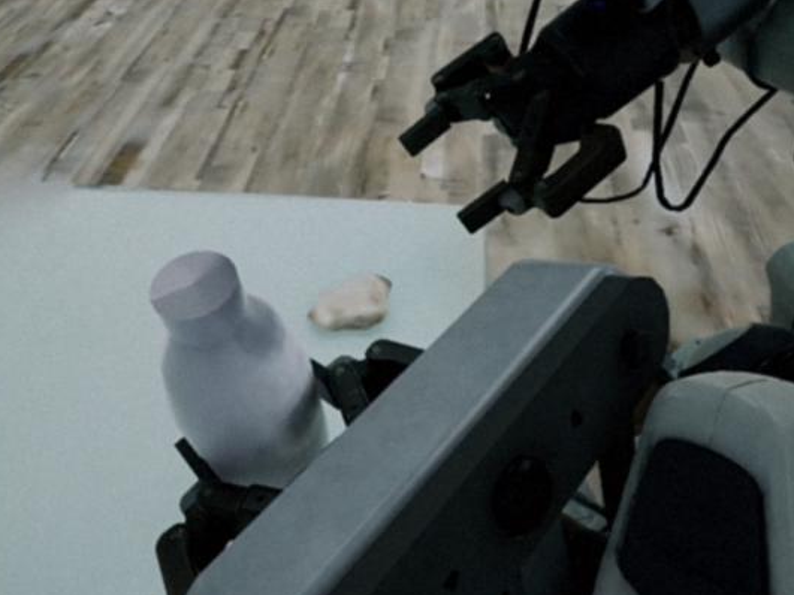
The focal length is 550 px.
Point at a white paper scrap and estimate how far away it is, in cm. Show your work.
Position in the image: (337, 314)
Edge pixels: (314, 304), (385, 301)
Apparent size = sqrt((385 - 314)^2 + (304 - 301)^2) = 71 px
Physical size ≈ 5.7 cm
Distance from the camera = focal length * physical size / apparent size = 550 * 5.7 / 71 = 44.2 cm
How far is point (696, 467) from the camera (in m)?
0.099
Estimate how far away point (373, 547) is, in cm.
8.9
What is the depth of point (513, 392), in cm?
10.4
